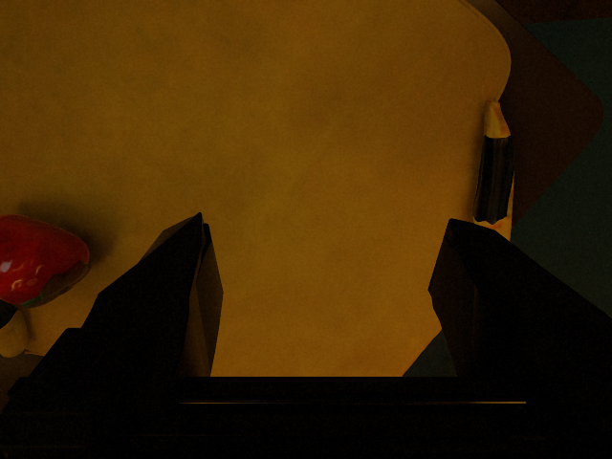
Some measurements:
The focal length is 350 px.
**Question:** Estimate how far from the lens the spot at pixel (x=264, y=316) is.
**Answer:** 0.228 metres

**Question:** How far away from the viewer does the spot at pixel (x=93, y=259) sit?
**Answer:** 0.198 metres

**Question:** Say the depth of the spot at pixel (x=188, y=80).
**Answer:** 0.165 metres

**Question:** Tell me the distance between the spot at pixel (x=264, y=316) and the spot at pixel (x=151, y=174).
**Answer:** 0.111 metres

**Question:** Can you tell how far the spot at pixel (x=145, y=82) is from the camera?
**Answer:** 0.163 metres

